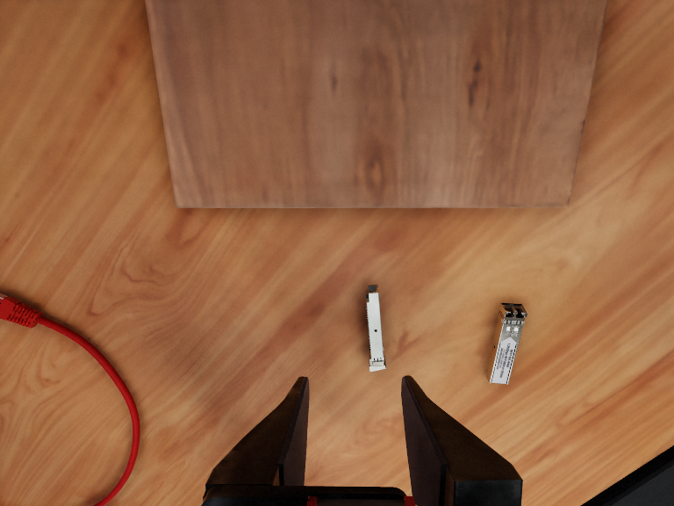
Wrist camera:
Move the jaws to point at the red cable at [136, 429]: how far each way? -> 0.157 m left, 0.068 m down
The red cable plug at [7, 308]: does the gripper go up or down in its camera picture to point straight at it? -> up
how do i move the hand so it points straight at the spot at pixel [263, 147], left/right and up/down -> 0.049 m left, 0.128 m up
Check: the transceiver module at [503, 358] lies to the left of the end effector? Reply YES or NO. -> NO
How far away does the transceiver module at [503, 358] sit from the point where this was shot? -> 0.271 m
